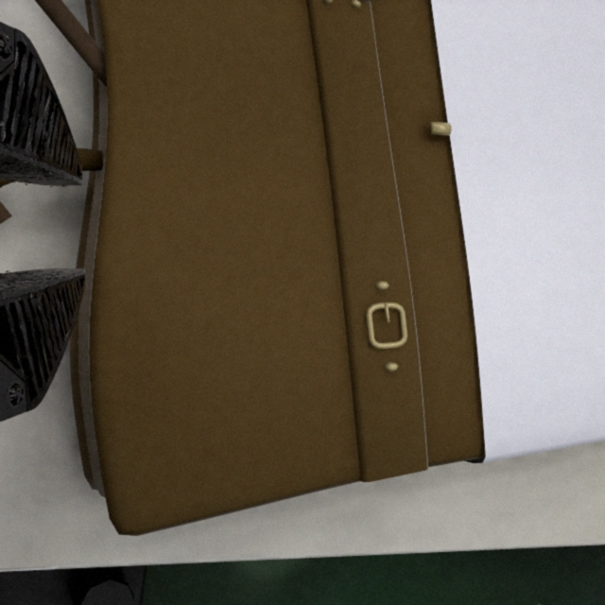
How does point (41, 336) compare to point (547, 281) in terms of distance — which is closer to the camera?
point (41, 336)

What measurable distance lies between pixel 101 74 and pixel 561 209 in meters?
0.207

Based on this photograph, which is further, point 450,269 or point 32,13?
point 450,269

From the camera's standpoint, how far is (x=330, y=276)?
27.9 centimetres

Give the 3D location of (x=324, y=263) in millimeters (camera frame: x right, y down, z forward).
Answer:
(8, -15, 278)

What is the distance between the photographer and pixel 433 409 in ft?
0.990

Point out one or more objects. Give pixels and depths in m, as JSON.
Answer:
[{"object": "folded brown bag", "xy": [71, 23], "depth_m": 0.242}]

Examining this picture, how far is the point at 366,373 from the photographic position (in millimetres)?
282

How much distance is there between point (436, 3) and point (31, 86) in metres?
0.207

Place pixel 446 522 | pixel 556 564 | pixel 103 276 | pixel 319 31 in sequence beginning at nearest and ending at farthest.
pixel 103 276 → pixel 319 31 → pixel 446 522 → pixel 556 564

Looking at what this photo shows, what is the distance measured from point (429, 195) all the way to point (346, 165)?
0.042 meters

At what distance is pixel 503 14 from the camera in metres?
0.324

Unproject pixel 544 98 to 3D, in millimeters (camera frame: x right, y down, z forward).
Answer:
(110, -93, 331)

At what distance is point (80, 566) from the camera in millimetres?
284

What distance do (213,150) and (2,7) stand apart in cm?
8.9

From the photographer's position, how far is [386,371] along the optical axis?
0.287 m

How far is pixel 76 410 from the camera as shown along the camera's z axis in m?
0.273

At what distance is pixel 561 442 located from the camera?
0.329 metres
